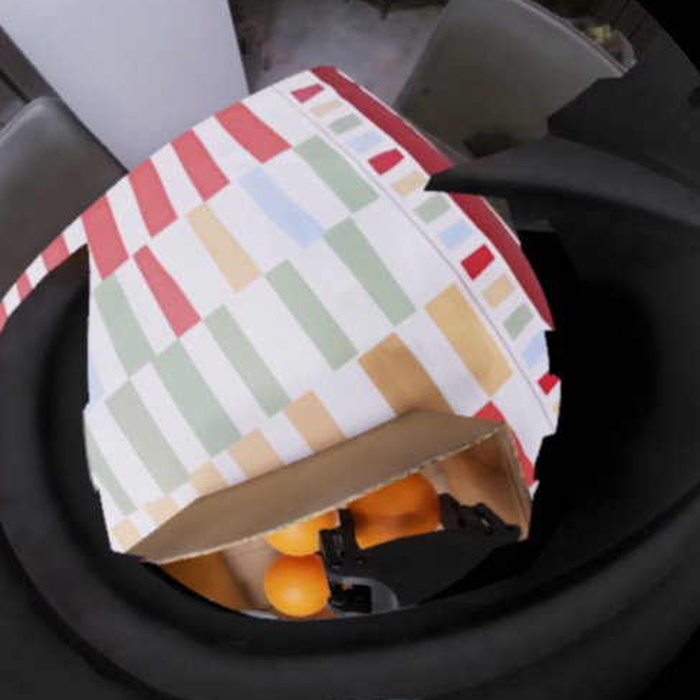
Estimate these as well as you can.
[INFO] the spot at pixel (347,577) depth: 10.6 cm
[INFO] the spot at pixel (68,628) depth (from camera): 0.7 cm
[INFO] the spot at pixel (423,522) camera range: 16.8 cm
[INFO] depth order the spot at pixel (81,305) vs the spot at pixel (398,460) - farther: The spot at pixel (398,460)
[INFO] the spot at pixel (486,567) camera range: 1.3 cm
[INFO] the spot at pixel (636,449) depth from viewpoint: 1.3 cm
